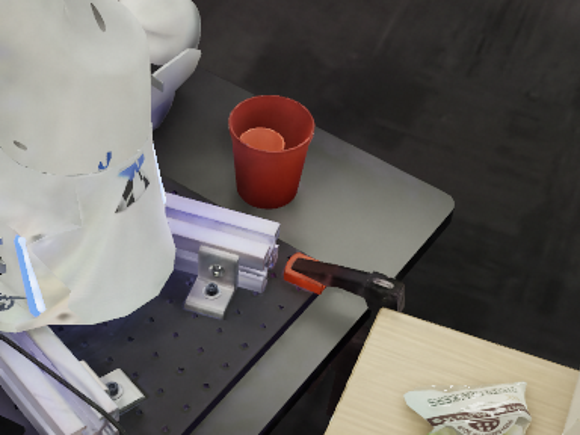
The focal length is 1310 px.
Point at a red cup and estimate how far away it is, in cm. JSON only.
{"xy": [266, 175], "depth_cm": 114.8}
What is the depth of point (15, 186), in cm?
91.8
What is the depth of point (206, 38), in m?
2.465
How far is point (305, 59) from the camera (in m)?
2.454
